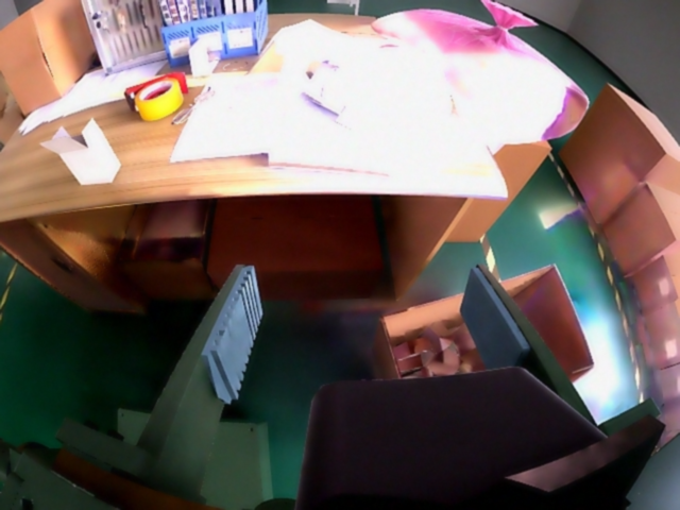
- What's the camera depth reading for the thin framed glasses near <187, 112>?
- 53 centimetres
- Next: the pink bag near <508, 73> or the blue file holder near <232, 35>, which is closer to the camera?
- the pink bag
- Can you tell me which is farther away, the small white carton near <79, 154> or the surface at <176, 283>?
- the surface at <176, 283>
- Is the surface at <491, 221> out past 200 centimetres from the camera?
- no
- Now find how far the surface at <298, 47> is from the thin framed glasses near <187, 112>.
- 27 centimetres
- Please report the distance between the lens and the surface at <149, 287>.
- 107 centimetres
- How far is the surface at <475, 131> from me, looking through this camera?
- 59 centimetres
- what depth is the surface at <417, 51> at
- 71 centimetres
